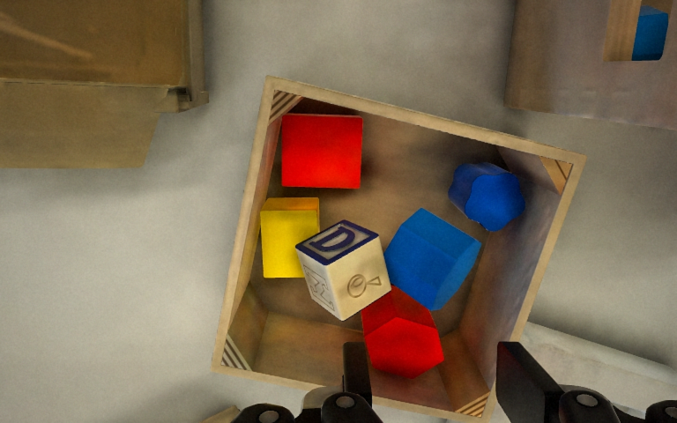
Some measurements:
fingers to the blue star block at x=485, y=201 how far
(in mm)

approx 86 mm

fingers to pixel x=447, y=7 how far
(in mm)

approx 167 mm

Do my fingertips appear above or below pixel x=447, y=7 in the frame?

below

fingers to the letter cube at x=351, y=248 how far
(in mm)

approx 57 mm

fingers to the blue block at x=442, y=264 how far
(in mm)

approx 47 mm

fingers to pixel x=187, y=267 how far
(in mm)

approx 153 mm

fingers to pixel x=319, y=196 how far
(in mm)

approx 112 mm

